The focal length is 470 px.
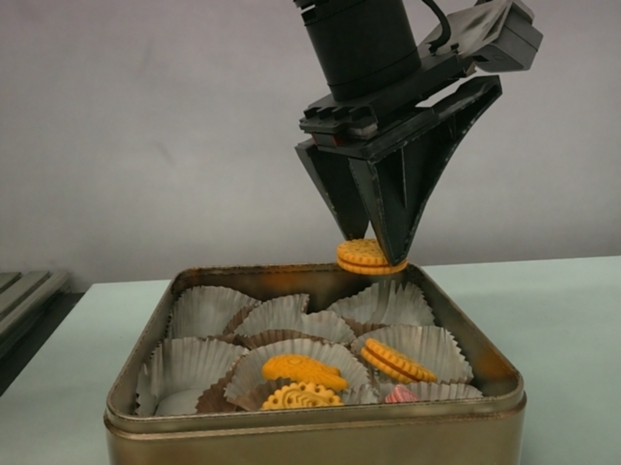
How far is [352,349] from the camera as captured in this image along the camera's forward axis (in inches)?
12.01

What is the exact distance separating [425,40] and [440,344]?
0.681 ft

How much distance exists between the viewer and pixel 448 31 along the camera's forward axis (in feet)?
0.910

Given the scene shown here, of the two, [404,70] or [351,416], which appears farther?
[404,70]

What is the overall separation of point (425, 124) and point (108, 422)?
20.9 cm

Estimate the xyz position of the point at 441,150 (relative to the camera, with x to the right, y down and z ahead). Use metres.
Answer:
(0.079, -0.050, 0.285)

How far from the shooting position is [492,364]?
0.800ft

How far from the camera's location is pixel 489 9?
0.940 feet

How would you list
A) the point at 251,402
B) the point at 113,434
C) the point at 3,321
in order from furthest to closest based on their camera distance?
the point at 3,321, the point at 251,402, the point at 113,434

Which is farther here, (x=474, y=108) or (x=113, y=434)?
(x=474, y=108)

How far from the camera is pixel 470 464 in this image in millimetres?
198

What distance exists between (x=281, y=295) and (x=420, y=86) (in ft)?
0.621

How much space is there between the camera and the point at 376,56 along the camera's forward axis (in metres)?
0.260

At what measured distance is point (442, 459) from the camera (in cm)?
19.6

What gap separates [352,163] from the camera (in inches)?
10.41

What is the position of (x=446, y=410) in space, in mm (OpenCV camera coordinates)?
(56, 73, 193)

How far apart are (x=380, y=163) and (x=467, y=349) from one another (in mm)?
120
